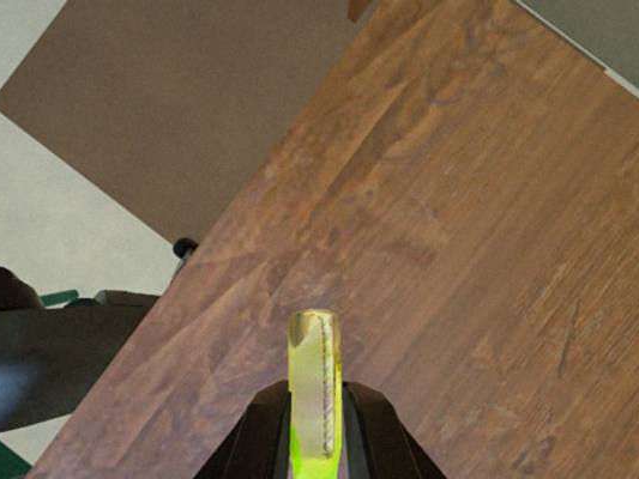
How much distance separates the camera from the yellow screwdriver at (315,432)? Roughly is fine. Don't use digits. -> three inches
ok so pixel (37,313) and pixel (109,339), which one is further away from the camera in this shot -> pixel (109,339)
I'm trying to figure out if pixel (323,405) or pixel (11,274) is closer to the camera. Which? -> pixel (323,405)
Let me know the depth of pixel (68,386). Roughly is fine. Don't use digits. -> nine inches
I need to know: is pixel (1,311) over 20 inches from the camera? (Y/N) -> N
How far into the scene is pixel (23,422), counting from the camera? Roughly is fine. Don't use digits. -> eight inches
